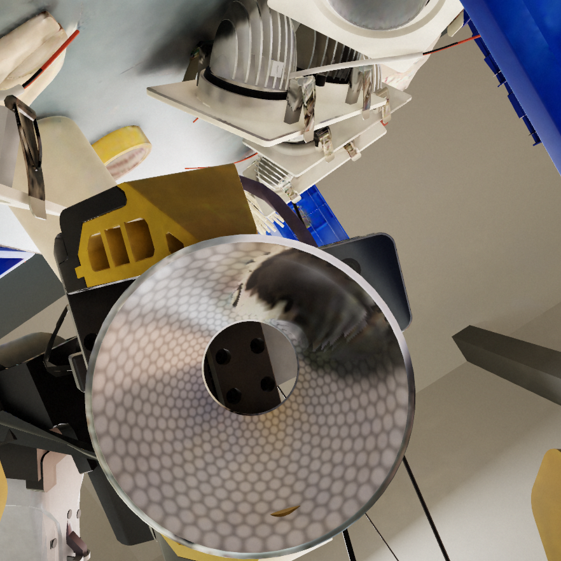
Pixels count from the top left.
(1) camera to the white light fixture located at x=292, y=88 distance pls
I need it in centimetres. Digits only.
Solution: 52.2
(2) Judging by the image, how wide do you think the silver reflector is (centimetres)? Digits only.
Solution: 7.6
